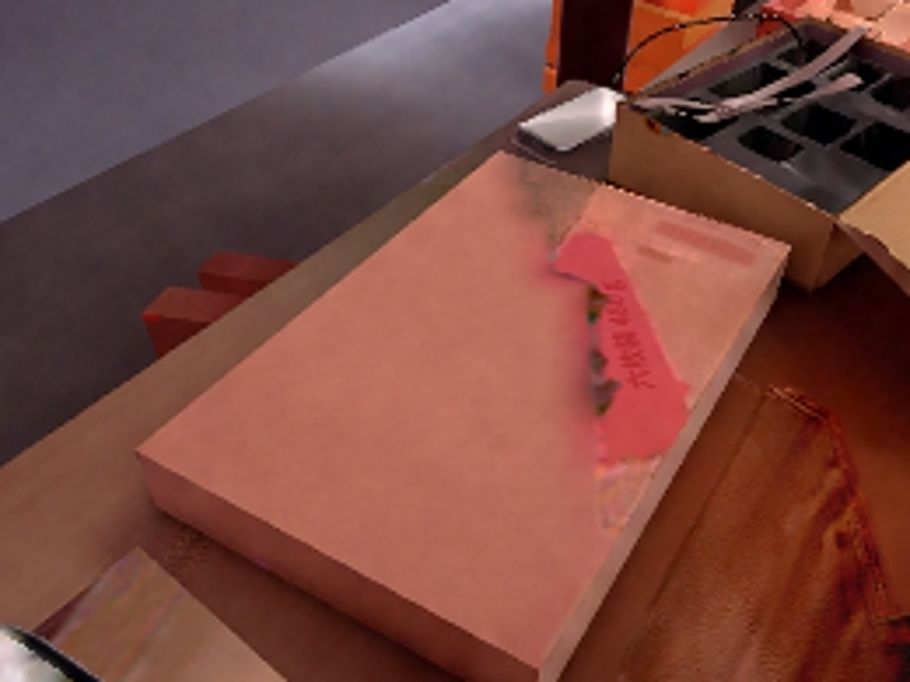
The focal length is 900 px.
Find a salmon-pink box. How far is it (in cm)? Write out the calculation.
Location: (544, 306)
Edges: (325, 292), (668, 488)
Size in pixels = √((668 - 325)² + (488 - 292)²) = 395 px
Real size ≈ 31.2 cm
Distance = focal length · real size / size in pixels = 900 · 31.2 / 395 = 71.1 cm
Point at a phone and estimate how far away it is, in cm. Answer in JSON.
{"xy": [554, 134], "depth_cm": 103.1}
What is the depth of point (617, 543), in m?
0.58
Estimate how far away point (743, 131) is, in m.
0.94
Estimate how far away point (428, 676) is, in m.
0.56
